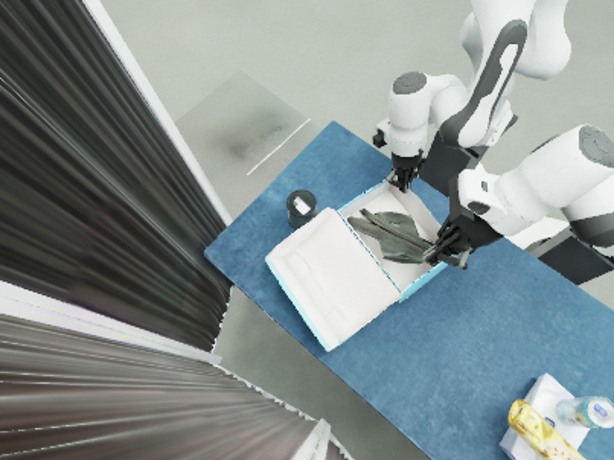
The distance from the camera to the dark slide sandal at (396,252) minus the distance to the light blue drink can at (604,413) comes out to 0.289 m.
Between the light blue drink can at (604,413) and the black cylindrical container at (302,210), the distance is 0.764 m.
A straight line from the spot at pixel (340,247) to the dark slide sandal at (396,252) would be 0.146 m long.
Along the camera's viewing axis, the spot at pixel (573,358) is 0.971 m out.
